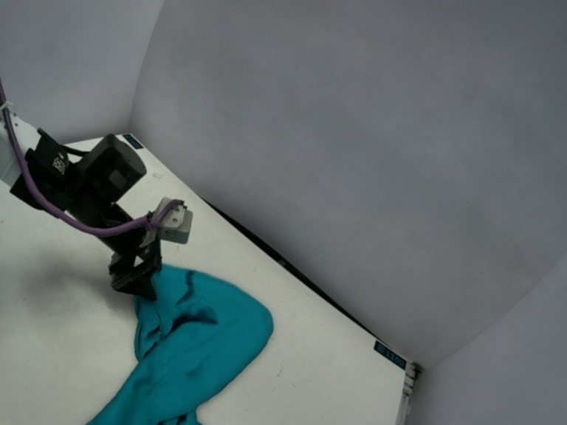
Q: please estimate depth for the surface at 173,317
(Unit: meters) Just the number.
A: 0.375
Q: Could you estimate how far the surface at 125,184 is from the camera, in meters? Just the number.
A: 0.267
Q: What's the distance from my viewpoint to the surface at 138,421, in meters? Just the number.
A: 0.217
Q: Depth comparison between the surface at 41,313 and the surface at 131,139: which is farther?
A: surface at 131,139
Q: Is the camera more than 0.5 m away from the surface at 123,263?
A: nope
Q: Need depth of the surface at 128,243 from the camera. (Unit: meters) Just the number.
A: 0.301
